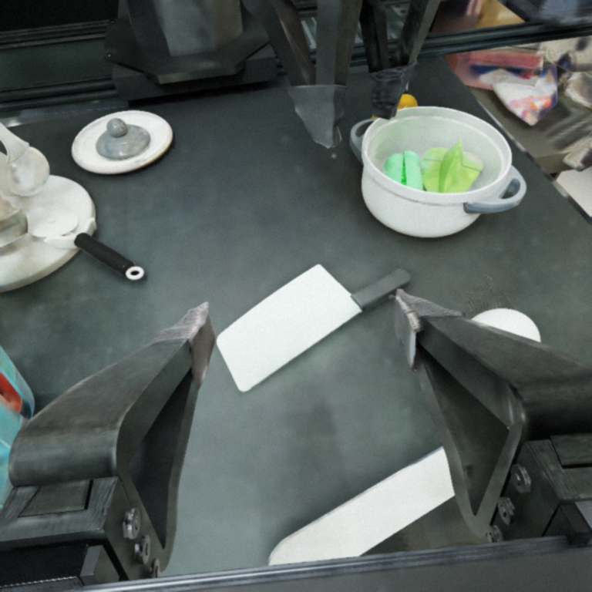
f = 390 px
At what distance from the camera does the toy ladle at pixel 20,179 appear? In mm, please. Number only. 308
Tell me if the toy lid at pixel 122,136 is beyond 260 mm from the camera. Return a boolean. True
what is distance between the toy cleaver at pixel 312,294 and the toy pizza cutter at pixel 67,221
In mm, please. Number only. 225
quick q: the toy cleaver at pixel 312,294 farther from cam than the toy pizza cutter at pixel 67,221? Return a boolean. False
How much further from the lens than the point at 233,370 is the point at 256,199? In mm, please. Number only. 101
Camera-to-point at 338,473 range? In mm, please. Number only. 231
